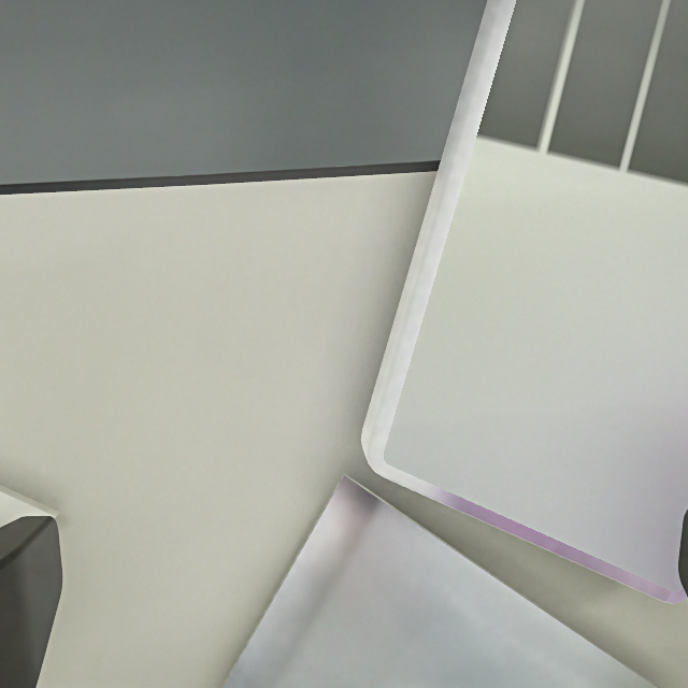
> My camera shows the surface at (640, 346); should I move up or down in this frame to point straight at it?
up
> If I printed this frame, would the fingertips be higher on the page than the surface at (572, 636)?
yes
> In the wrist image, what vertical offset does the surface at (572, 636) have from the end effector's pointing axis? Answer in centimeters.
down 5.0 centimetres
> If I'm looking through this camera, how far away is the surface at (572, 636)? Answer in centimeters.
about 17.4 centimetres
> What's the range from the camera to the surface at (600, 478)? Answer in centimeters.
about 15.5 centimetres
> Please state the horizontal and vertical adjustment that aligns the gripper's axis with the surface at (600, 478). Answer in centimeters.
right 4.7 centimetres; down 1.0 centimetres
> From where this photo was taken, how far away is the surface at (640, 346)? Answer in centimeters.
about 15.3 centimetres
